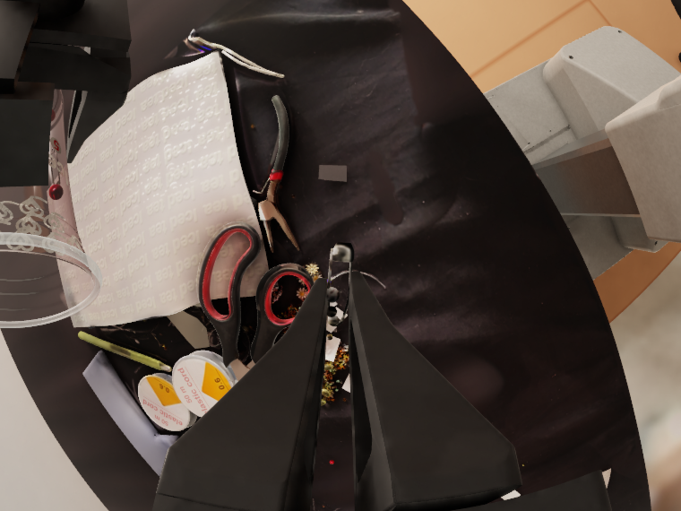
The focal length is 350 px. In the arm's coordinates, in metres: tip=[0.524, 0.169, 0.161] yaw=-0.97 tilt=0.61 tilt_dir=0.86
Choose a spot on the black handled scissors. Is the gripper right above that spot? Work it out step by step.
Black handled scissors: at (266, 316)
Going straight down, the gripper lands at: (370, 246)
Gap right in the image ≈ -0.072 m
Gap up in the image ≈ -0.052 m
Image right, in the arm's axes = (cos(yaw), sin(yaw)) = (cos(-0.97), sin(-0.97)) = (0.565, -0.825)
Image up, in the arm's axes = (-sin(yaw), cos(yaw)) = (0.825, 0.565)
Move = gap right × image right + gap up × image up = -0.072 × (0.565, -0.825) + (-0.052) × (0.825, 0.565) = (-0.084, 0.030) m
Goal = tip + move = (0.524, 0.169) + (-0.084, 0.030) = (0.440, 0.199) m
Length of the move = √((-0.084)² + 0.030²) = 0.089 m
Lined up (within 0.02 m)? 0.089 ≥ 0.02, so no
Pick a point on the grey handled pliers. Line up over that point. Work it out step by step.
Grey handled pliers: at (270, 204)
Going straight down, the gripper lands at: (370, 246)
Gap right in the image ≈ -0.073 m
Gap up in the image ≈ 0.030 m
Image right, in the arm's axes = (cos(yaw), sin(yaw)) = (cos(-0.97), sin(-0.97)) = (0.565, -0.825)
Image up, in the arm's axes = (-sin(yaw), cos(yaw)) = (0.825, 0.565)
Move = gap right × image right + gap up × image up = -0.073 × (0.565, -0.825) + 0.030 × (0.825, 0.565) = (-0.016, 0.077) m
Goal = tip + move = (0.524, 0.169) + (-0.016, 0.077) = (0.508, 0.246) m
Length of the move = √((-0.016)² + 0.077²) = 0.079 m
Lined up before moving (within 0.02 m)? 0.079 ≥ 0.02, so no
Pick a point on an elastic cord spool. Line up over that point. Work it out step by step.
Elastic cord spool: at (161, 412)
Going straight down, the gripper lands at: (370, 246)
Gap right in the image ≈ -0.189 m
Gap up in the image ≈ -0.172 m
Image right, in the arm's axes = (cos(yaw), sin(yaw)) = (cos(-0.97), sin(-0.97)) = (0.565, -0.825)
Image up, in the arm's axes = (-sin(yaw), cos(yaw)) = (0.825, 0.565)
Move = gap right × image right + gap up × image up = -0.189 × (0.565, -0.825) + (-0.172) × (0.825, 0.565) = (-0.249, 0.059) m
Goal = tip + move = (0.524, 0.169) + (-0.249, 0.059) = (0.275, 0.228) m
Length of the move = √((-0.249)² + 0.059²) = 0.256 m
Lined up before moving (within 0.02 m)? 0.256 ≥ 0.02, so no
